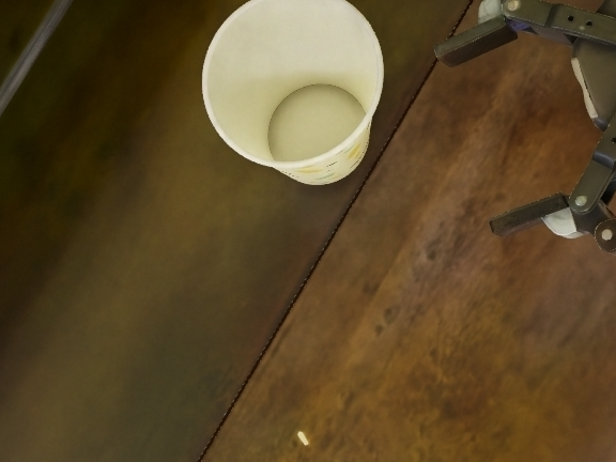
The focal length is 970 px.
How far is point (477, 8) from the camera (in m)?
0.574
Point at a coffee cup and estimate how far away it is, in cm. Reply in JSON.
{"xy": [259, 75], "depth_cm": 53.0}
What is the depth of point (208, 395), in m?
0.557
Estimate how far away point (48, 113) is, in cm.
60.0
